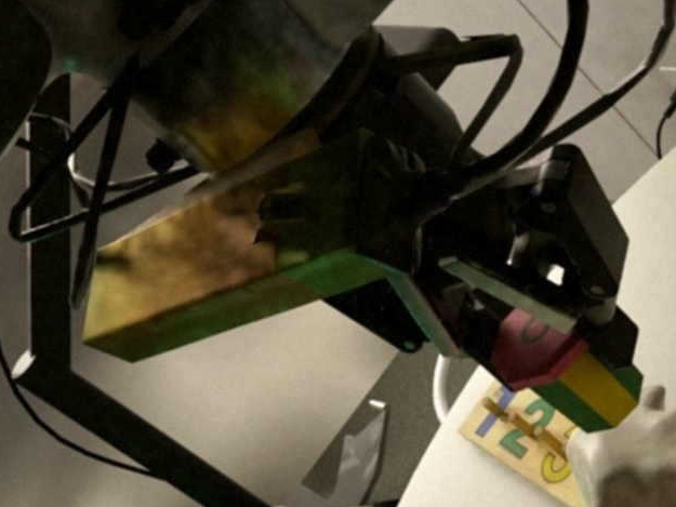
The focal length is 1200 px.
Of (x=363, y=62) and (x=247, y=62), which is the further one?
(x=363, y=62)

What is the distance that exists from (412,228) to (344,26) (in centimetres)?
9.5

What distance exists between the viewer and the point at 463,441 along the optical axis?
808 mm

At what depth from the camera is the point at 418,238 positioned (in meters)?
0.340

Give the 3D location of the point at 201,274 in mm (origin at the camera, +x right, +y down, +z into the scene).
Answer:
(-43, 6, 377)

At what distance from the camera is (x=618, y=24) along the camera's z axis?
1.930 meters

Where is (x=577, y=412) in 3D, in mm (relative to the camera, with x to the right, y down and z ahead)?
(103, 68, 508)

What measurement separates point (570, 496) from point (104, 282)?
36.3 centimetres

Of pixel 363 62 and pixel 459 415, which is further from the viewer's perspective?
pixel 459 415

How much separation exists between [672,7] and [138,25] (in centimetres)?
16.1

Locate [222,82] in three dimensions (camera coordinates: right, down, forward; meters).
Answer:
(-0.037, -0.055, 0.390)

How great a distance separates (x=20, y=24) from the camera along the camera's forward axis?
0.377 metres

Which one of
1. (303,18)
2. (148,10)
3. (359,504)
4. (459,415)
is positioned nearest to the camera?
(148,10)

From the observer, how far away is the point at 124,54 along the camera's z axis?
0.389 m

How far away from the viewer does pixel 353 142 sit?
34.1 cm

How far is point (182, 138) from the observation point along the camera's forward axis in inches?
16.20

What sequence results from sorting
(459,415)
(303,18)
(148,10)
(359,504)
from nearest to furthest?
(148,10), (303,18), (459,415), (359,504)

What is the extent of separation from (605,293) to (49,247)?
558 mm

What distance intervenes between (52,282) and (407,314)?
453 mm

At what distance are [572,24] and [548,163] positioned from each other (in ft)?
0.482

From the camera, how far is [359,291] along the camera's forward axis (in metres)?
0.513

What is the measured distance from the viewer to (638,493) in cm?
54.8

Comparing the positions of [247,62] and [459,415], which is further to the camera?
[459,415]
